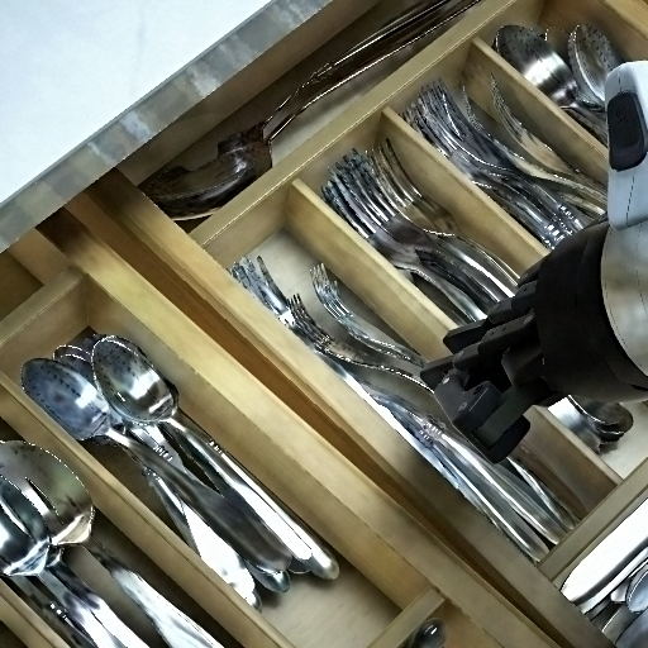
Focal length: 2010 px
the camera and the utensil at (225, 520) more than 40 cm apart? Yes
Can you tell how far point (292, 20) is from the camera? 89.5 cm
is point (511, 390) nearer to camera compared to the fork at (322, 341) Yes
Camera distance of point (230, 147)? 105.4 cm
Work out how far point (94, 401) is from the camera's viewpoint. 95.4 cm
